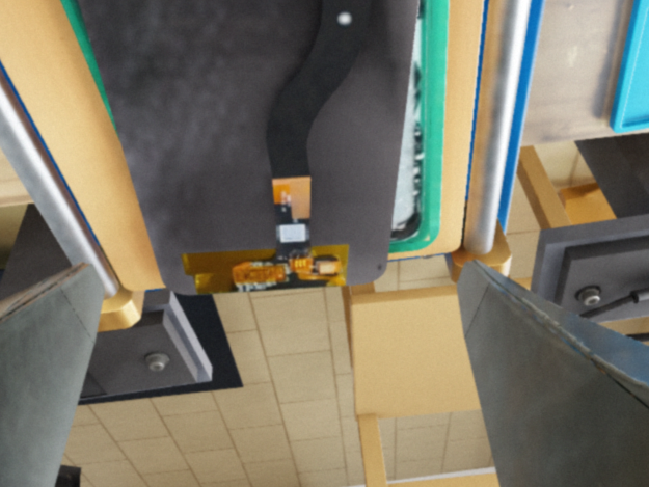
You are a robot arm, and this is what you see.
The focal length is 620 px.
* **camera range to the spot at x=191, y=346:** 42.5 centimeters.
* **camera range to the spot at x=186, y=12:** 13.3 centimeters.
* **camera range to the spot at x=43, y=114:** 15.7 centimeters.
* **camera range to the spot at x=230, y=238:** 18.7 centimeters.
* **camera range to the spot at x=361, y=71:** 14.7 centimeters.
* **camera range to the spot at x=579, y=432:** 9.1 centimeters.
